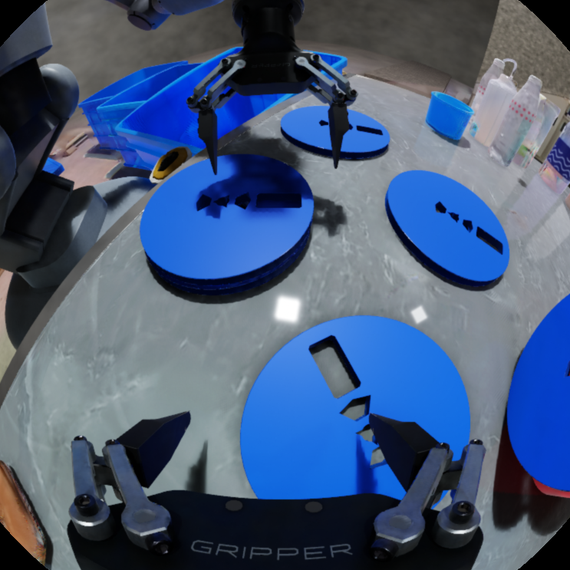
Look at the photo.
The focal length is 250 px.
Camera-to-spot at <278, 62> range? Give it in cm.
16.1 cm
Which one is closer to the lens, the spot at <224, 363> or the clear water bottle at <518, 127>, in this image?
the spot at <224, 363>
What depth would a depth sensor at the camera report for the blue cup at <453, 119>? Give it in cm.
34.6 cm
Distance of the clear water bottle at <518, 127> relative to the blue cup at <453, 119>? Give it in cm.
14.3 cm
Between the spot at <265, 278> and the spot at <57, 199>, which is at greater depth?
the spot at <57, 199>
